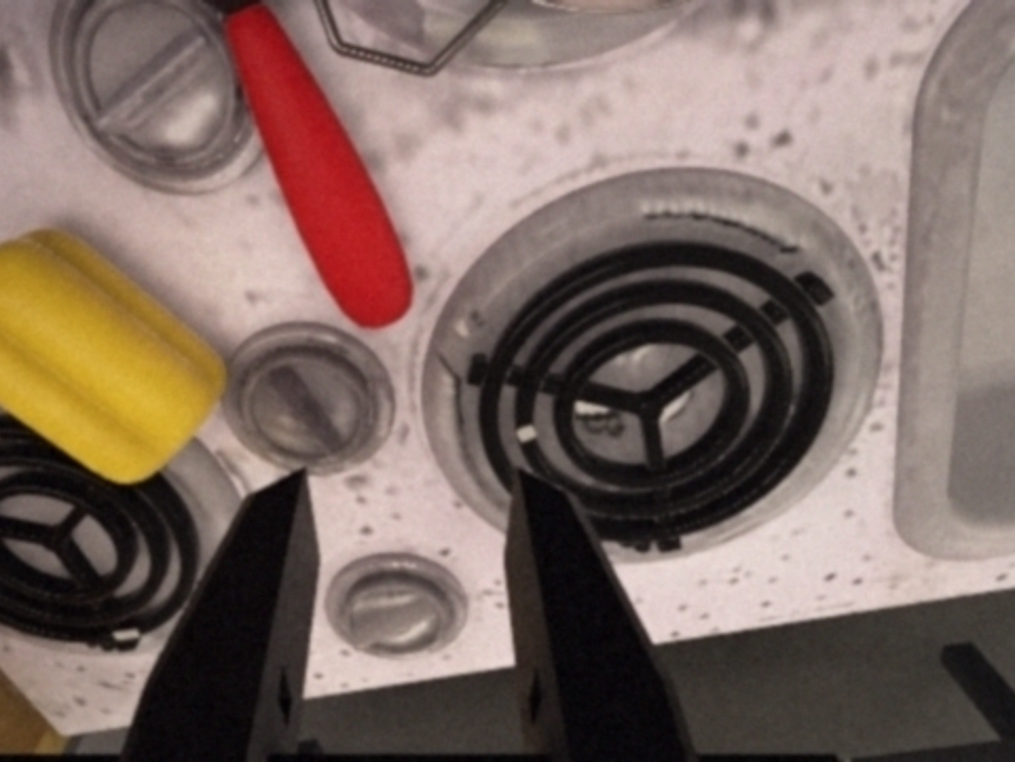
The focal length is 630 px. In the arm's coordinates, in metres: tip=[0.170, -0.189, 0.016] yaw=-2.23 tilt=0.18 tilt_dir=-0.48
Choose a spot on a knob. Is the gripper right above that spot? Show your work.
Knob: pixel (294, 405)
Spot straight below the gripper: (423, 312)
Error right in the picture ≈ -0.037 m
Error up in the picture ≈ -0.025 m
Picture right, in the arm's axes = (cos(yaw), sin(yaw)) = (cos(-2.23), sin(-2.23)) = (-0.612, -0.790)
Picture up, in the arm's axes = (-sin(yaw), cos(yaw)) = (0.790, -0.612)
Move = error right × picture right + error up × picture up = -0.037 × (-0.612, -0.790) + (-0.025) × (0.790, -0.612) = (0.003, 0.045) m
Goal = tip + move = (0.170, -0.189) + (0.003, 0.045) = (0.173, -0.144) m
Length of the move = √(0.003² + 0.045²) = 0.045 m
Lined up (within 0.02 m)? 0.045 ≥ 0.02, so no
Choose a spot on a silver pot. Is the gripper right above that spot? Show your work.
Silver pot: pixel (390, 60)
Spot straight below the gripper: (423, 312)
Error right in the picture ≈ -0.006 m
Error up in the picture ≈ 0.066 m
Picture right, in the arm's axes = (cos(yaw), sin(yaw)) = (cos(-2.23), sin(-2.23)) = (-0.612, -0.790)
Picture up, in the arm's axes = (-sin(yaw), cos(yaw)) = (0.790, -0.612)
Move = error right × picture right + error up × picture up = -0.006 × (-0.612, -0.790) + 0.066 × (0.790, -0.612) = (0.056, -0.036) m
Goal = tip + move = (0.170, -0.189) + (0.056, -0.036) = (0.226, -0.225) m
Length of the move = √(0.056² + (-0.036)²) = 0.067 m
Lined up (within 0.02 m)? 0.067 ≥ 0.02, so no
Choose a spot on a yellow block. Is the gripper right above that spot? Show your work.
Yellow block: pixel (77, 354)
Spot straight below the gripper: (423, 312)
Error right in the picture ≈ -0.083 m
Error up in the picture ≈ 0.003 m
Picture right, in the arm's axes = (cos(yaw), sin(yaw)) = (cos(-2.23), sin(-2.23)) = (-0.612, -0.790)
Picture up, in the arm's axes = (-sin(yaw), cos(yaw)) = (0.790, -0.612)
Move = error right × picture right + error up × picture up = -0.083 × (-0.612, -0.790) + 0.003 × (0.790, -0.612) = (0.053, 0.064) m
Goal = tip + move = (0.170, -0.189) + (0.053, 0.064) = (0.223, -0.125) m
Length of the move = √(0.053² + 0.064²) = 0.083 m
Lined up (within 0.02 m)? 0.083 ≥ 0.02, so no
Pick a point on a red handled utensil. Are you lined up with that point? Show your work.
Red handled utensil: pixel (373, 293)
Spot straight below the gripper: (423, 312)
Error right in the picture ≈ -0.013 m
Error up in the picture ≈ 0.010 m
Picture right, in the arm's axes = (cos(yaw), sin(yaw)) = (cos(-2.23), sin(-2.23)) = (-0.612, -0.790)
Picture up, in the arm's axes = (-sin(yaw), cos(yaw)) = (0.790, -0.612)
Move = error right × picture right + error up × picture up = -0.013 × (-0.612, -0.790) + 0.010 × (0.790, -0.612) = (0.016, 0.004) m
Goal = tip + move = (0.170, -0.189) + (0.016, 0.004) = (0.186, -0.185) m
Length of the move = √(0.016² + 0.004²) = 0.016 m
Lined up (within 0.02 m)? 0.016 < 0.02, so yes
